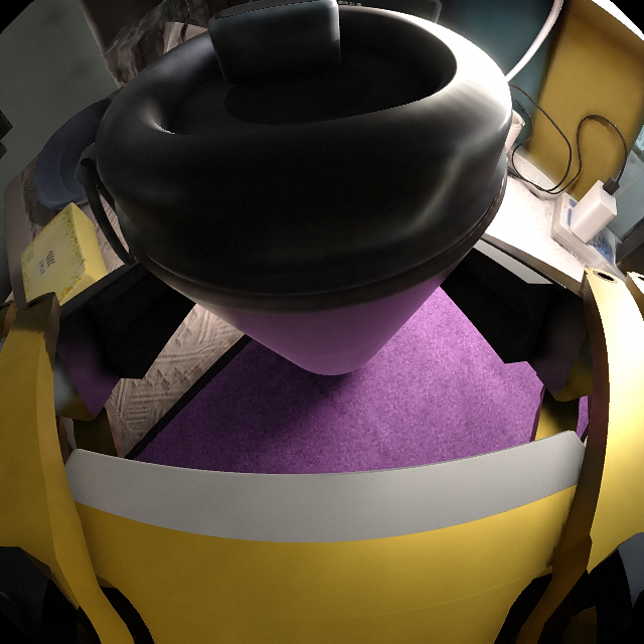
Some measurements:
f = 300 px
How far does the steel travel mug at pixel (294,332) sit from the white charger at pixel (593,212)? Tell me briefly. It comes to 330 mm.
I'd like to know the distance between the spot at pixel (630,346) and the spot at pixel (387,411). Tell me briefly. Around 194 mm, point to point.
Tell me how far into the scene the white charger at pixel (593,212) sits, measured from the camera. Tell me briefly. Maybe 196 mm.
